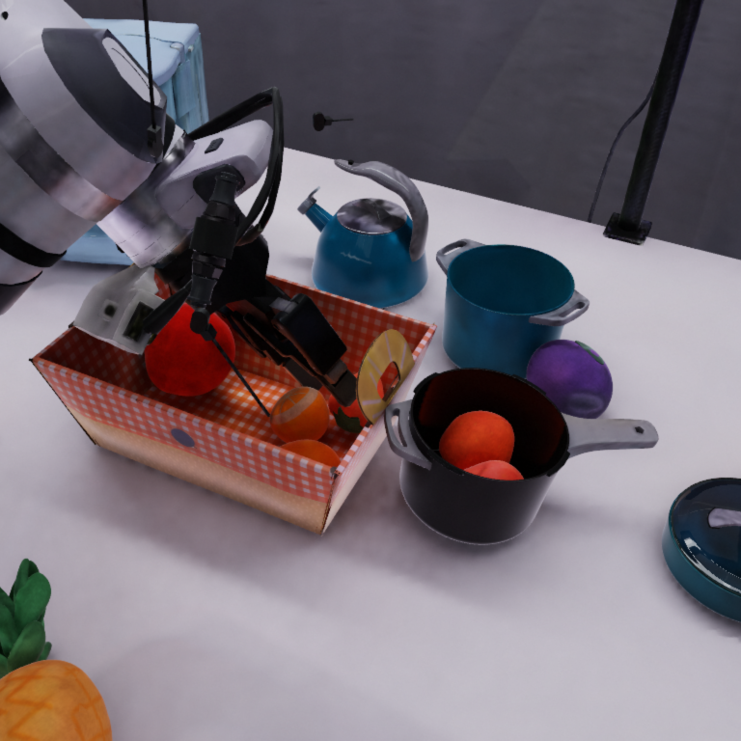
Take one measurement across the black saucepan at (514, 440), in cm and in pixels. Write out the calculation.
Real span ≈ 11.3 cm
Opposite edges: (467, 367), (547, 491)
Apparent span = √((547 - 467)² + (491 - 367)²) = 148 px
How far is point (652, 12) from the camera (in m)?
1.224
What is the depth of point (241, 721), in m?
0.505
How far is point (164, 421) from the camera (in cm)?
58.5
